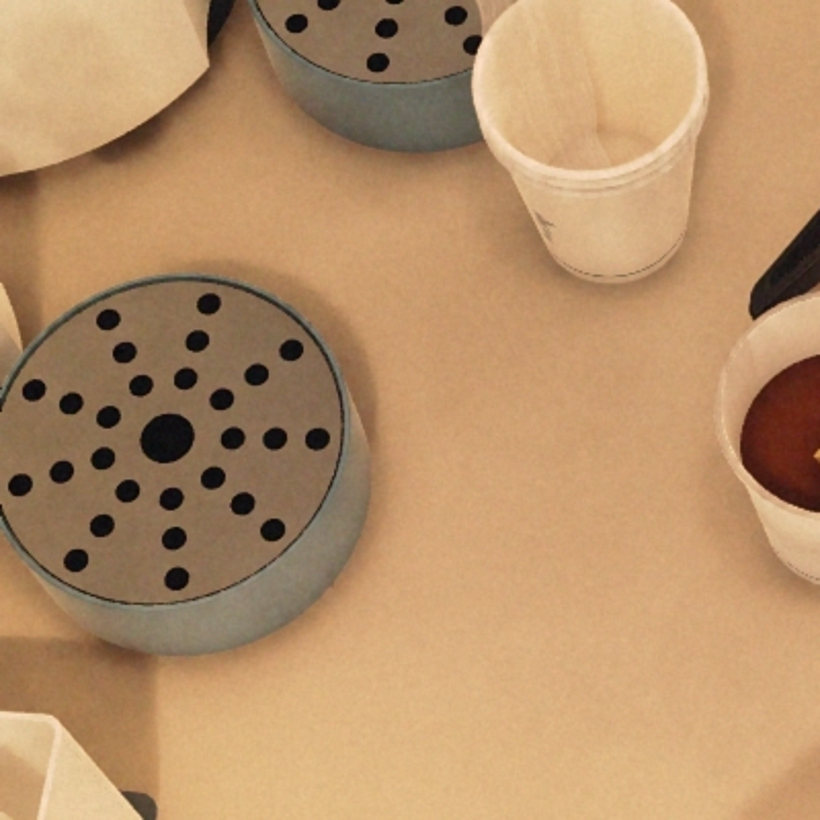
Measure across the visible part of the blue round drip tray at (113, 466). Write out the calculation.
Physical size ≈ 12.3 cm
Opposite edges: (185, 273), (185, 655)
Size in the image = 655 - 273 = 382 px
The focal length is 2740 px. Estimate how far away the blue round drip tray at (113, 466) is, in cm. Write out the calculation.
Distance = focal length * physical size / size in the image = 2740 * 12.3 / 382 = 88.2 cm
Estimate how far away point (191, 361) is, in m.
0.873
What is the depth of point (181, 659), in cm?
88.0
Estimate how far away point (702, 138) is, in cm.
94.6
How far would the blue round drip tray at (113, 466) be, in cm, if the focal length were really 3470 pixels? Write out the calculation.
Distance = focal length * physical size / size in the image = 3470 * 12.3 / 382 = 111.7 cm
